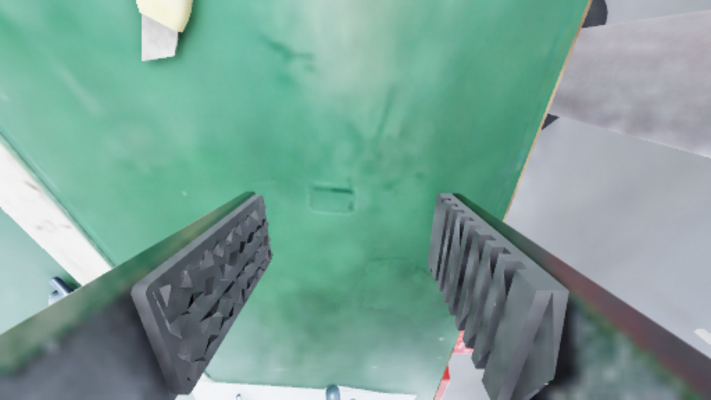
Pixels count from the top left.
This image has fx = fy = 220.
Prompt: What's the fingertip-to-target distance if the target is the spot at (356, 85)?
Response: 8 cm

Prompt: Does the end effector need a leftward or rightward shift to align with the spot at (35, 38)?
Response: left

Prompt: Gripper-to-spot at (329, 142) alignment offset, please.
Response: left 1 cm / up 2 cm

Prompt: Would the hand remain short of the spot at (329, 142) following a 10 cm forward move along its axis? (Y/N)
Response: N

Prompt: remaining TCP advance to the spot at (35, 38)?
Response: 6 cm

